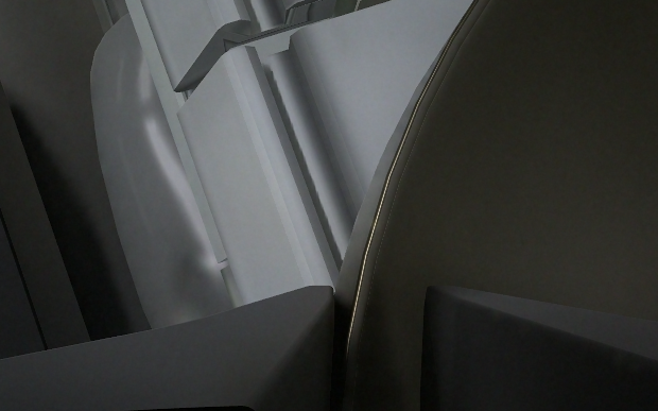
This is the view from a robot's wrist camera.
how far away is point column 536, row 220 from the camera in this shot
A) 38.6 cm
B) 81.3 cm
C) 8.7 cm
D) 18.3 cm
C
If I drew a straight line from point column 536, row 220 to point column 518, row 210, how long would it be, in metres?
0.004 m
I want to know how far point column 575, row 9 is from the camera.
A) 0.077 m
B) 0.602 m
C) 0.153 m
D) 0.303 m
A
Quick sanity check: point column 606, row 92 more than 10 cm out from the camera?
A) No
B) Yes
A
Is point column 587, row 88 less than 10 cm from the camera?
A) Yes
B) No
A
